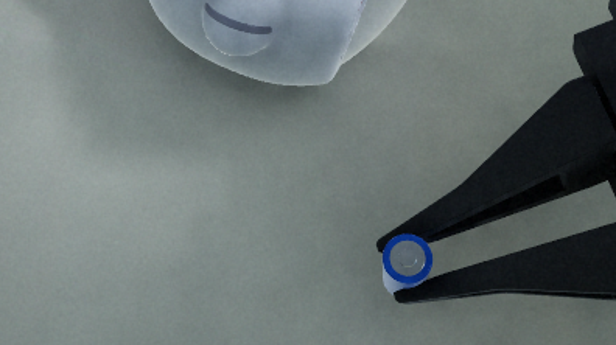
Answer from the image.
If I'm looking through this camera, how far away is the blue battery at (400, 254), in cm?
About 22.6 centimeters

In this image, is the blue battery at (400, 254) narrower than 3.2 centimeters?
Yes

